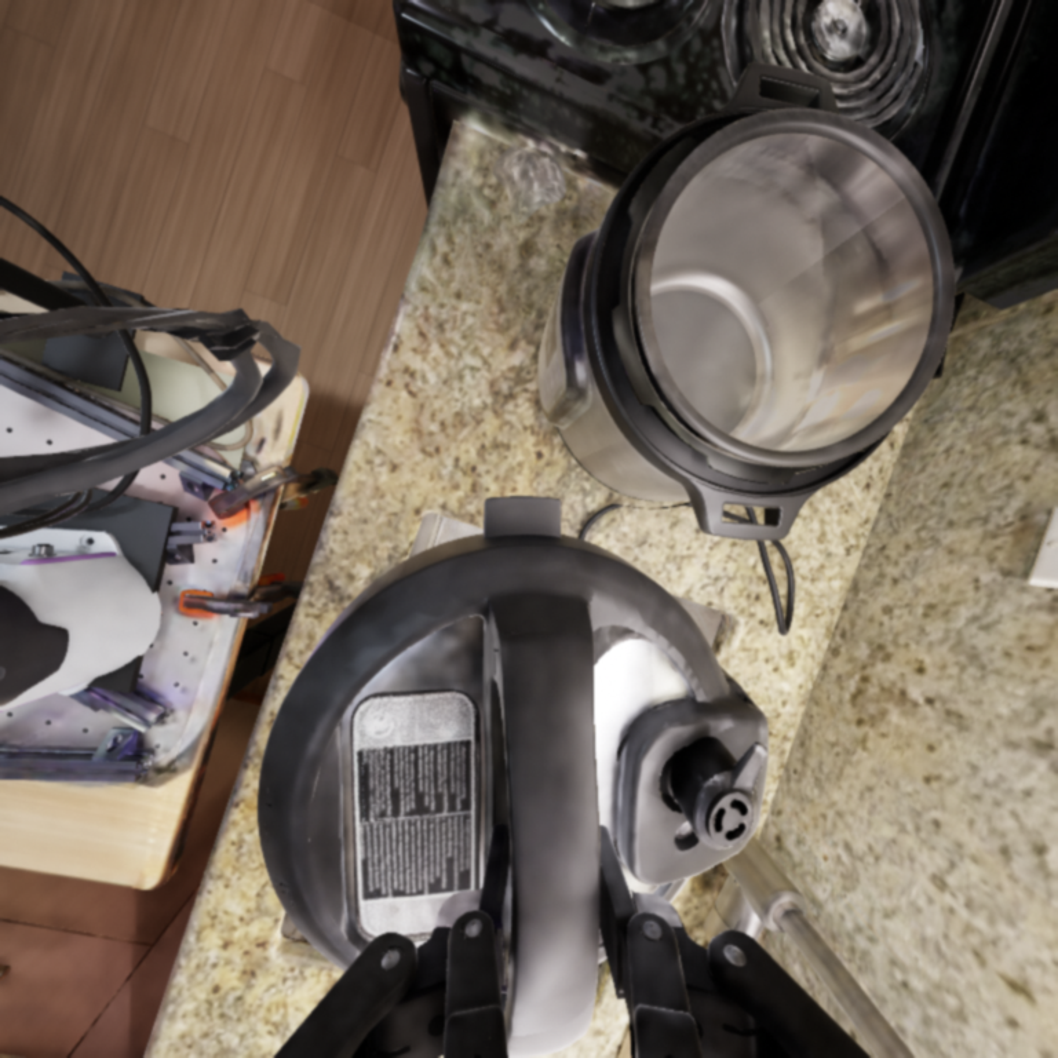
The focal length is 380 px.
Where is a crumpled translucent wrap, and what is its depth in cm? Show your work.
Location: (531, 171)
Endpoints: (505, 189), (560, 167)
Apparent size = √((560 − 505)² + (189 − 167)²) = 59 px
Physical size ≈ 6.4 cm
Distance from the camera = focal length × physical size ÷ apparent size = 380 × 6.4 ÷ 59 = 41.2 cm
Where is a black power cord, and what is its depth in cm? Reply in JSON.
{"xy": [781, 623], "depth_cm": 40.4}
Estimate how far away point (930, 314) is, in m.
0.231
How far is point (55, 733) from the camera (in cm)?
45.3
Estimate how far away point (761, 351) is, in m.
0.356
